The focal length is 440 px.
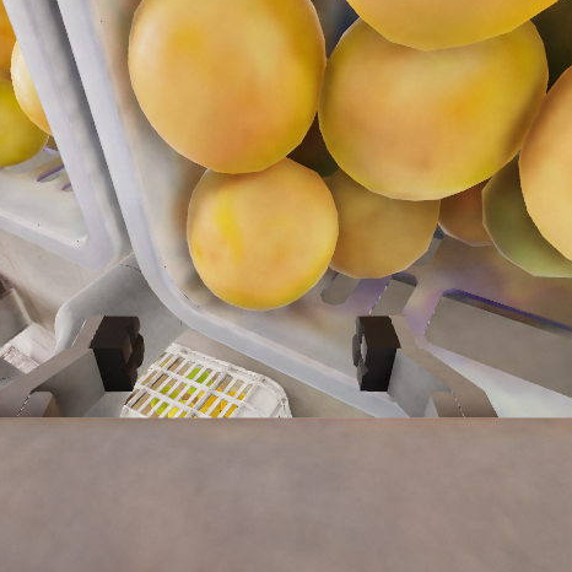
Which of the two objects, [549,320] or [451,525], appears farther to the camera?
[549,320]

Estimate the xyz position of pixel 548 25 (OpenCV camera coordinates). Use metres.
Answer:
(0.072, -0.072, 0.126)

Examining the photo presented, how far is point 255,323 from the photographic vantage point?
0.190 meters

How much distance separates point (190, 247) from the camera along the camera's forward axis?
0.180m

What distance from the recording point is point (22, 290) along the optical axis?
3.819ft

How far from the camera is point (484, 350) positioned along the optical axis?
484 millimetres

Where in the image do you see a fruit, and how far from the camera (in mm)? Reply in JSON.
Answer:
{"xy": [260, 221], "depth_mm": 156}

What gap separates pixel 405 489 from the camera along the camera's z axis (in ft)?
0.263

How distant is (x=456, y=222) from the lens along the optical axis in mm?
197

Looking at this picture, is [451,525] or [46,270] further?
[46,270]

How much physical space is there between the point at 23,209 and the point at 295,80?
0.195 metres

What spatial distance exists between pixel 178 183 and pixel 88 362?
3.52 inches

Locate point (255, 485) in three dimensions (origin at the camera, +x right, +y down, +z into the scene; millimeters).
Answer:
(-6, 36, 80)

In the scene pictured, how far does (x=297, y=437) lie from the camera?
8.8 centimetres

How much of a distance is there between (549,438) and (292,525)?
2.13 inches

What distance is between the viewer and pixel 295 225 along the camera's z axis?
157 mm

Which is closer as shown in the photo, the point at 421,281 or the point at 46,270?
the point at 421,281
